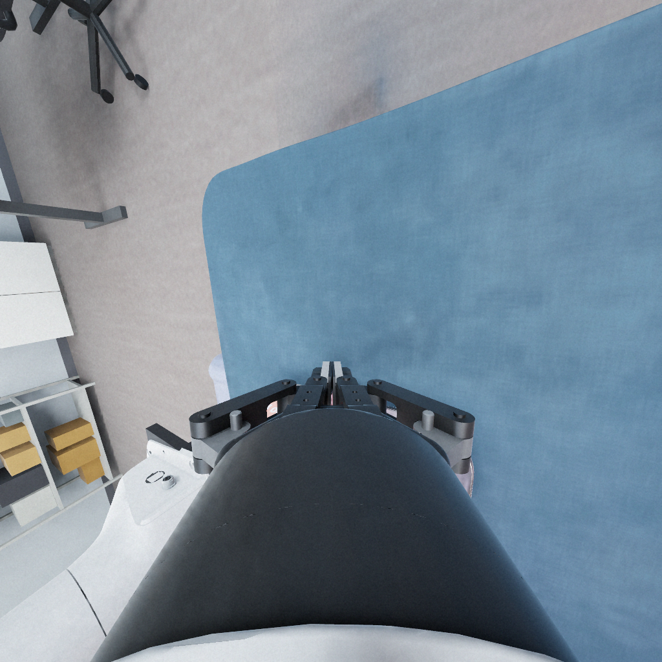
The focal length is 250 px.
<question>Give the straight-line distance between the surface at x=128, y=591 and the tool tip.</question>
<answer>0.314 m.</answer>
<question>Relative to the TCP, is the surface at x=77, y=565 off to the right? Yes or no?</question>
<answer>No.</answer>
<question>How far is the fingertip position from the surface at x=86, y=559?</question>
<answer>0.343 m.</answer>
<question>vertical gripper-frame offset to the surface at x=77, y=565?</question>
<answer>0.221 m down.</answer>
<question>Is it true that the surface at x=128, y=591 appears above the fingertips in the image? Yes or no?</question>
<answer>No.</answer>
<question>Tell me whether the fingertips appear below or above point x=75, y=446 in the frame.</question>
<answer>Above.</answer>
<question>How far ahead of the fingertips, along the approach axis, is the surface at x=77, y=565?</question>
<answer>0.035 m.</answer>
